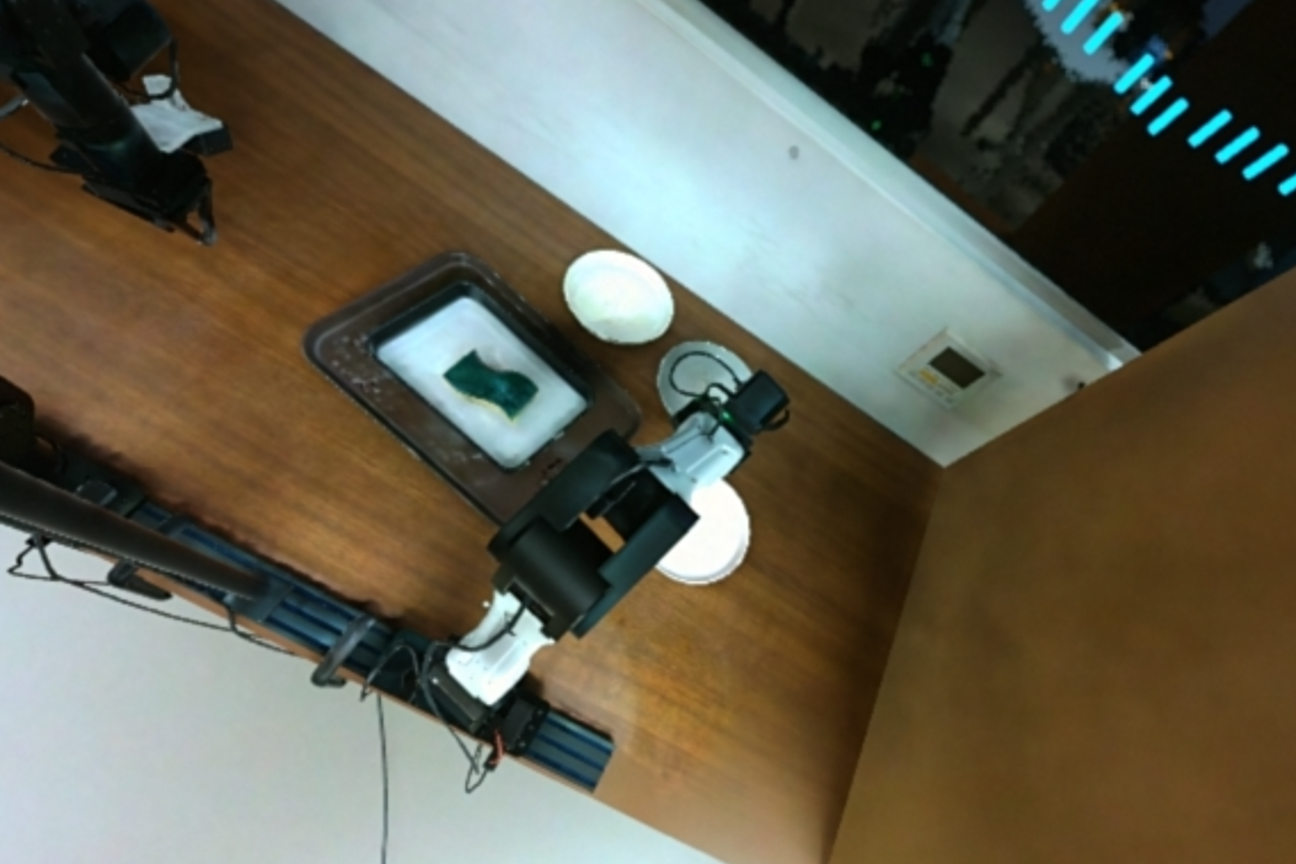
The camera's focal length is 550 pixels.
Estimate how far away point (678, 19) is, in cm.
70.5
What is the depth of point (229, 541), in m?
0.65
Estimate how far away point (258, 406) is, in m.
0.70
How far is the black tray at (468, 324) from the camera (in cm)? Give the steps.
Actual size: about 26.5 cm
Edge pixels: (411, 309), (554, 439)
Size in pixels = sqrt((554 - 411)^2 + (439 - 309)^2) = 193 px
Depth = focal length * actual size / size in pixels = 550 * 26.5 / 193 = 75.5 cm
